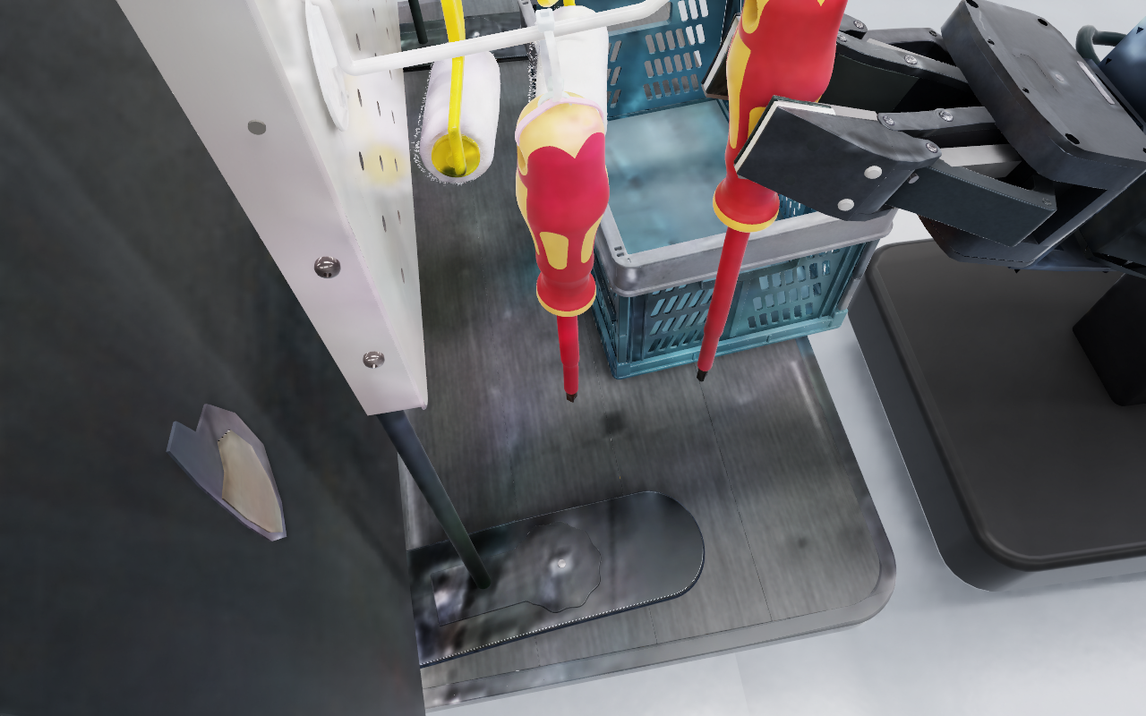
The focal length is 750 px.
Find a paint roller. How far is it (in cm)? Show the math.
Position in the image: (454, 89)
Edges: (424, 111), (497, 122)
Apparent size = sqrt((497 - 424)**2 + (122 - 111)**2) = 74 px
Actual size ~ 4.1 cm
Depth = focal length * actual size / apparent size = 750 * 4.1 / 74 = 41.6 cm
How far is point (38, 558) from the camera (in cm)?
13.4
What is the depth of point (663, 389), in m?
0.598
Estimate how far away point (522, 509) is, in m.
0.551
